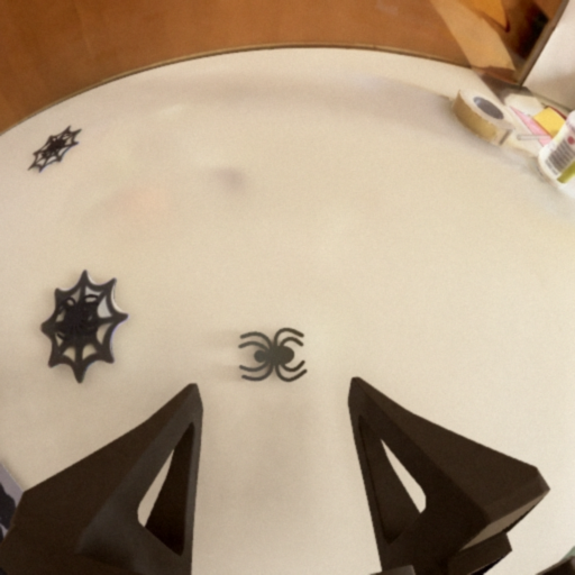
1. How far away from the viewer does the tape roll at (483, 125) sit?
Approximately 20.2cm
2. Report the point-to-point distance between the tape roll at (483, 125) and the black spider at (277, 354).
Approximately 27.5cm
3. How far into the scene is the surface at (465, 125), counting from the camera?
Approximately 21.8cm
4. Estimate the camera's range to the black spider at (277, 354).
Approximately 13.6cm
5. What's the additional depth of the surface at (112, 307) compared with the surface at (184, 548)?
Approximately 7.7cm
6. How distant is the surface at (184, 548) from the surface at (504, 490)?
Approximately 8.9cm
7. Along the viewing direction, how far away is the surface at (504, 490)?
Approximately 3.3cm
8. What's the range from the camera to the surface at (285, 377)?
Approximately 13.1cm
